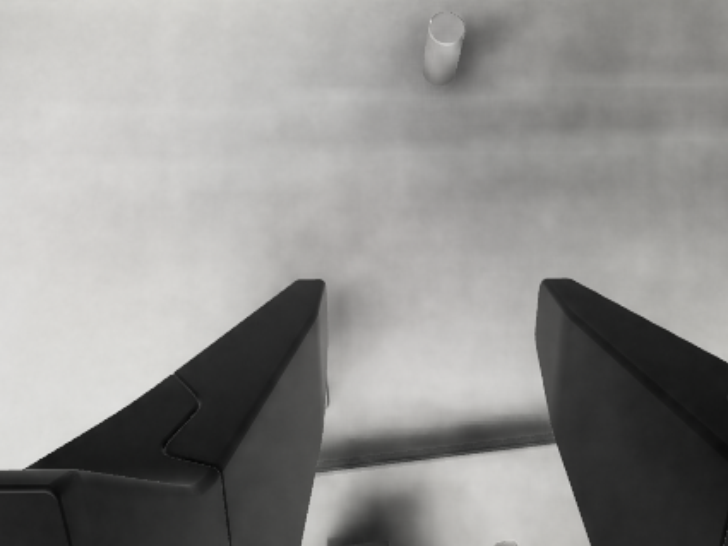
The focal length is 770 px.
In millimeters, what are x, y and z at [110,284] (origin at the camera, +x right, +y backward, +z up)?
(-54, -165, -3)

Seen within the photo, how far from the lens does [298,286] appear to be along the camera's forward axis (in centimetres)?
10.3

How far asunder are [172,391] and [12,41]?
137 mm

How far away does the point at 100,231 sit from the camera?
0.549 feet

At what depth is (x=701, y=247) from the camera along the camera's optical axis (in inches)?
6.52

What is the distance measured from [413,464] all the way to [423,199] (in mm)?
56

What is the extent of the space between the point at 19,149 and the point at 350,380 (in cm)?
8.9

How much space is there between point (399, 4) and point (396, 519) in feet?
0.372

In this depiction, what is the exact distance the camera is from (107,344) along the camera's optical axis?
162 mm

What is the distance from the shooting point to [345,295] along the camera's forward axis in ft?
0.538

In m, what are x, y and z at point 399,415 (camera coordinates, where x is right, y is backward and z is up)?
(0.007, -0.159, -0.029)

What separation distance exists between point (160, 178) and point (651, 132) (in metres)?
0.110

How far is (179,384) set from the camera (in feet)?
0.243

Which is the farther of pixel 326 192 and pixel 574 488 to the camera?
pixel 326 192

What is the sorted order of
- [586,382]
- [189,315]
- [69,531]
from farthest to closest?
[189,315], [586,382], [69,531]

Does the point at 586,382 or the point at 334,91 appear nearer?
the point at 586,382

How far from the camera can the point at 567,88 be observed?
0.568 ft

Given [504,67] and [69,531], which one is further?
[504,67]

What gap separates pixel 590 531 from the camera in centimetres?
9.0

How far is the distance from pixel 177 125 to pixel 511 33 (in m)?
0.079

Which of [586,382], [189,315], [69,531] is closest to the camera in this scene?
[69,531]

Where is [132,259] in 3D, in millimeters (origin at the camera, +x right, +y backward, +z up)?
(-50, -166, 3)

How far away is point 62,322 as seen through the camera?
163mm
